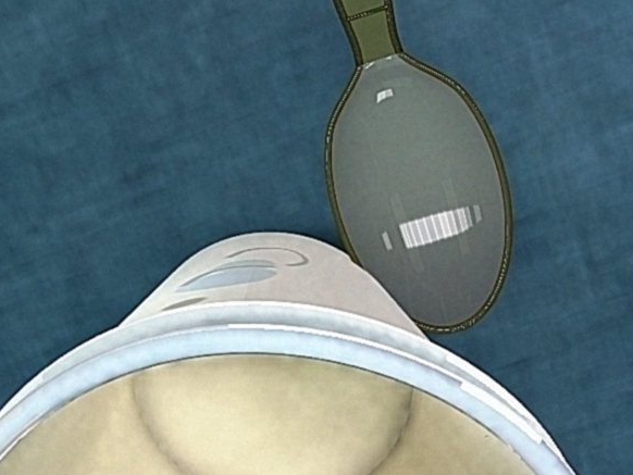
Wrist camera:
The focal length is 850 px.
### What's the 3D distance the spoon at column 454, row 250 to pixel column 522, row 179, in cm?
approx. 1.8 cm

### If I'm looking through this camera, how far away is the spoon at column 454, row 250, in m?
approx. 0.160 m

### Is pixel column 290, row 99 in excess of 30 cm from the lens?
no

